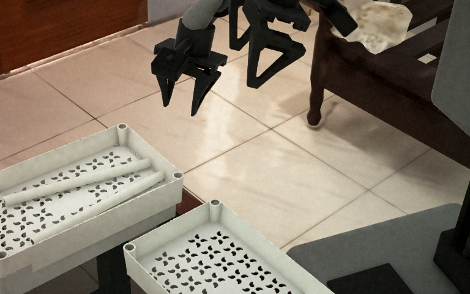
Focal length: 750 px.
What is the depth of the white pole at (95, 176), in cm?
122.9
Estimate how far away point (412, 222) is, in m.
1.66
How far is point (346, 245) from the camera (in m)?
1.58
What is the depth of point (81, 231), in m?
1.12
